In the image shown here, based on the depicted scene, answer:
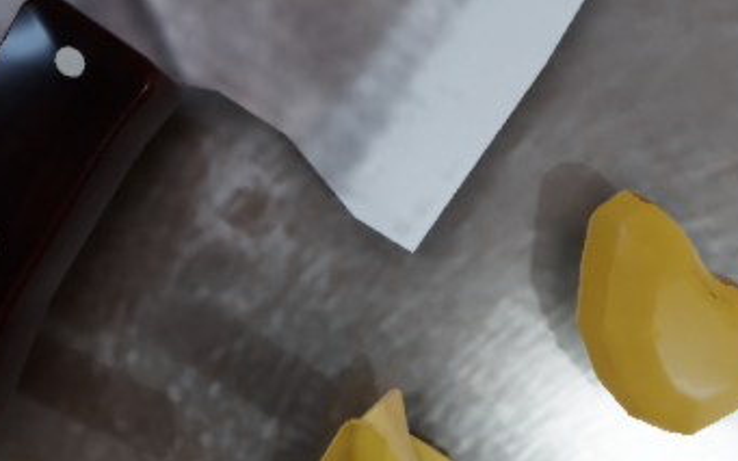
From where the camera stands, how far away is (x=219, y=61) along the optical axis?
102 mm

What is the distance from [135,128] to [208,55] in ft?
0.07

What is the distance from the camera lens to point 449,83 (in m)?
0.10

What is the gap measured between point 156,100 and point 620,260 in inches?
4.15

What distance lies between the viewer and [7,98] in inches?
3.69

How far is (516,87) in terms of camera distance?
0.11m

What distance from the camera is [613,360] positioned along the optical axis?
0.330 feet

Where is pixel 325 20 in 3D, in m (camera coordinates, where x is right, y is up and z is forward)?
(-0.008, 0.042, 0.103)

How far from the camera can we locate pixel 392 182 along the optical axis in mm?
105

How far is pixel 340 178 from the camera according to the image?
4.10 inches

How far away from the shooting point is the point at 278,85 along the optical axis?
0.10 m

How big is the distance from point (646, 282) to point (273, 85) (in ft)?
0.30

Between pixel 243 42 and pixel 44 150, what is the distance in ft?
0.15

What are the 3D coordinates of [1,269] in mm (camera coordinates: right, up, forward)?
(-74, -9, 95)

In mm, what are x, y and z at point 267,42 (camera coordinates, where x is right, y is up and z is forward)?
(-20, 37, 102)

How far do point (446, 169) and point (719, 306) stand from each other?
0.229ft

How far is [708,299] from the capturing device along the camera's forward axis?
0.10 m
